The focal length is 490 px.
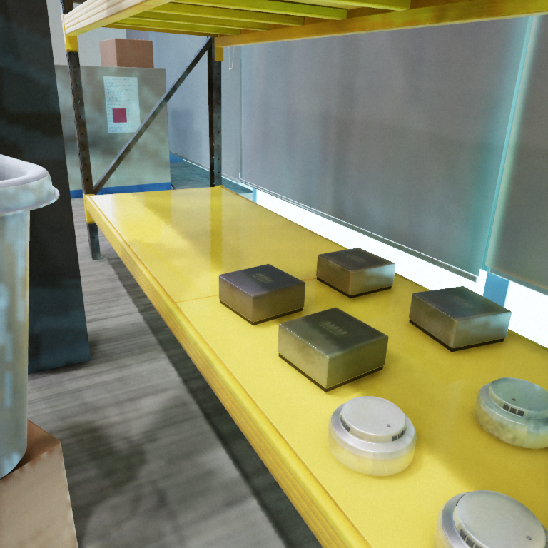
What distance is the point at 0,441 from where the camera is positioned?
1.718ft

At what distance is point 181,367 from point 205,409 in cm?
16.7

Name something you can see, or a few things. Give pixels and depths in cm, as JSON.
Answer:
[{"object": "box", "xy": [300, 371], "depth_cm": 68.9}]

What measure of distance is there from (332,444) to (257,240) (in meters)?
0.779

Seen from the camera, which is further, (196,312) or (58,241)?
(58,241)

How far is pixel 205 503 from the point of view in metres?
0.762

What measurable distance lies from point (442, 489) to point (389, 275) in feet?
1.717

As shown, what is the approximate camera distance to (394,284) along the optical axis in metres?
1.021

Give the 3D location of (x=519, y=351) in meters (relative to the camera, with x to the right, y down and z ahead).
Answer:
(0.386, 0.122, 0.780)

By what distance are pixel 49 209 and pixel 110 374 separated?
37.3cm

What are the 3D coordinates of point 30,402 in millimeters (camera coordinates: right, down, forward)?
(-484, 255, 983)

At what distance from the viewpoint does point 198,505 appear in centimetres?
75.7

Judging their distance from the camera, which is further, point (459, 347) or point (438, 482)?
point (459, 347)

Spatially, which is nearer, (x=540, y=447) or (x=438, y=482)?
(x=438, y=482)

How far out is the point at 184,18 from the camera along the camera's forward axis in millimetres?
1245

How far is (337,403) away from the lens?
63.4 cm

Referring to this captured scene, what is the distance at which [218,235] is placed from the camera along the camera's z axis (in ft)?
4.250

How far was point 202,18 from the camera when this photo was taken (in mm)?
1266
